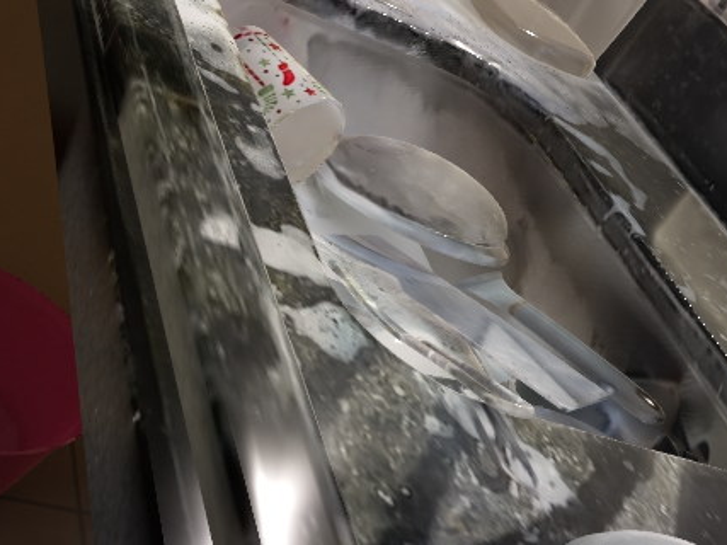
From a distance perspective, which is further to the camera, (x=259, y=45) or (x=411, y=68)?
(x=411, y=68)

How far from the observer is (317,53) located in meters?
0.959

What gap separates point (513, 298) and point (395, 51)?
23.3cm

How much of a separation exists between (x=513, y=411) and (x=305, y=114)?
0.414 metres

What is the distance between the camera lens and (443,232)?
0.868 metres

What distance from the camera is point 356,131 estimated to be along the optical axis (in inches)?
39.60

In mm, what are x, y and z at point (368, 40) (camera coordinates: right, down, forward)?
(4, -178, 966)

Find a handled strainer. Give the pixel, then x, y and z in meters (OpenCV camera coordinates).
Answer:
[412, 205], at (0.034, -0.046, 0.868)

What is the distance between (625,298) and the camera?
2.779 feet

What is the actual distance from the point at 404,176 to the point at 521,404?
35.4 centimetres

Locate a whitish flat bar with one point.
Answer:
[486,326]

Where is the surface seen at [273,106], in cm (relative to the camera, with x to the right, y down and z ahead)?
(-5.9, -10.9, 82.9)

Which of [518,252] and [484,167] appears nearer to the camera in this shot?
[518,252]

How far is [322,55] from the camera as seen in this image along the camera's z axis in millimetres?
961

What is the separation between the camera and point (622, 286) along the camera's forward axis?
0.853 meters

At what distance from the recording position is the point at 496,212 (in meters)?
0.910

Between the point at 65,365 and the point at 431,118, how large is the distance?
880 millimetres

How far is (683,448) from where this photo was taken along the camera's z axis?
0.765 metres

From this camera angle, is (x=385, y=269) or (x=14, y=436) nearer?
(x=385, y=269)
